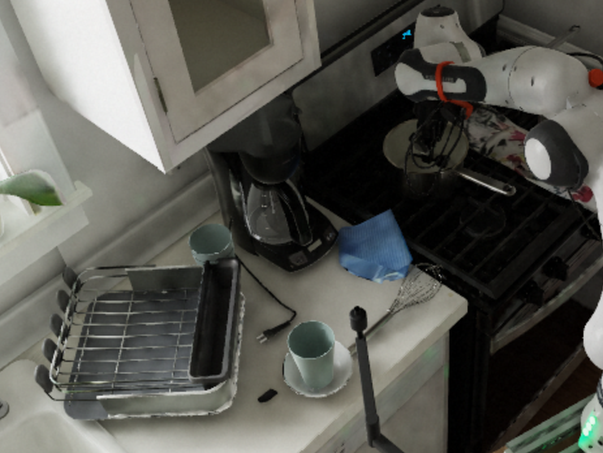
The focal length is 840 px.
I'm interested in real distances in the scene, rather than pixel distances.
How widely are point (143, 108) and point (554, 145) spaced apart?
631 mm

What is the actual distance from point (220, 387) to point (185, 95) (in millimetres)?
529

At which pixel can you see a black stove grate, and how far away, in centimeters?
(513,268), 174.6 centimeters

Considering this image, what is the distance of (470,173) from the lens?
182.1cm

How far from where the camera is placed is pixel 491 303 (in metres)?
1.73

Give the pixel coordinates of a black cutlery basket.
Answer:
(209, 348)

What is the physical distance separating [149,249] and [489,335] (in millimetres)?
786

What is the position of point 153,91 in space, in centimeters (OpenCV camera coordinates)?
(-22.1, -20.2, 132.3)

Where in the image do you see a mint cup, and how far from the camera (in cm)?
(305, 339), 161.5 cm

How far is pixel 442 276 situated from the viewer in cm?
180.4

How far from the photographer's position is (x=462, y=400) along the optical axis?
6.784ft

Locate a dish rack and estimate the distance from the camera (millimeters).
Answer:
[155, 340], 1730 millimeters

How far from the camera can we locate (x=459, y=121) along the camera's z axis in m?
1.72

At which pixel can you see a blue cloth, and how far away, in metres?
(362,254), 1.852 metres

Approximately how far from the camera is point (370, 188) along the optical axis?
2.06m

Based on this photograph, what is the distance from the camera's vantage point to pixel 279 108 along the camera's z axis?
1749 mm

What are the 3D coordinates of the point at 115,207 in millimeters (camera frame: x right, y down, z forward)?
(-390, -37, 1842)

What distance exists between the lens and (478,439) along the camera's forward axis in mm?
2153
